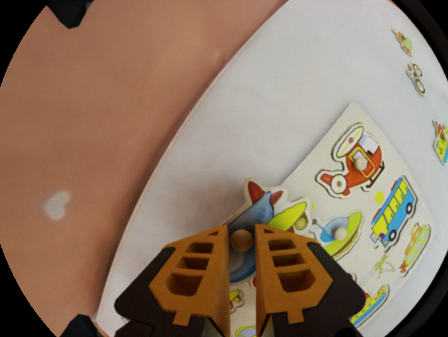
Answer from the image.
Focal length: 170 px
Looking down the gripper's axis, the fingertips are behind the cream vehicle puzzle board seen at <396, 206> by 2.6 cm.
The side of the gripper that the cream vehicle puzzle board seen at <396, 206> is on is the right.
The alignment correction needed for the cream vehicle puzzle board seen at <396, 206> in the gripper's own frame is 16.8 cm right and 1.8 cm down.
